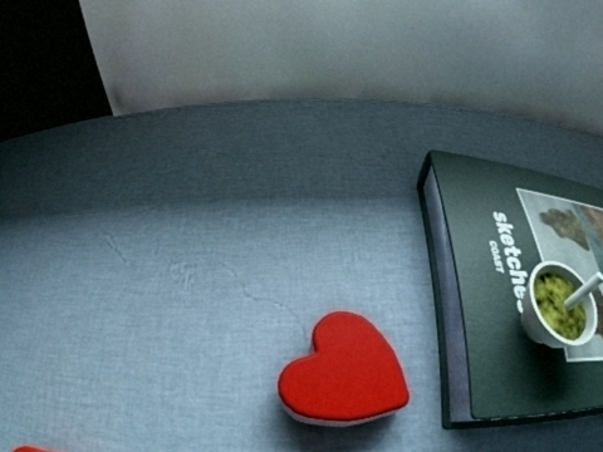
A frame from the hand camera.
### Say the depth of the small white bowl at <567, 303>.
A) 0.197 meters
B) 0.122 meters
B)

### Say the depth of the red heart at <346, 369>.
A) 0.097 meters
B) 0.137 meters
C) 0.069 meters
B)

### Say the depth of pixel <569, 438>.
A) 0.129 meters
B) 0.269 meters
A)

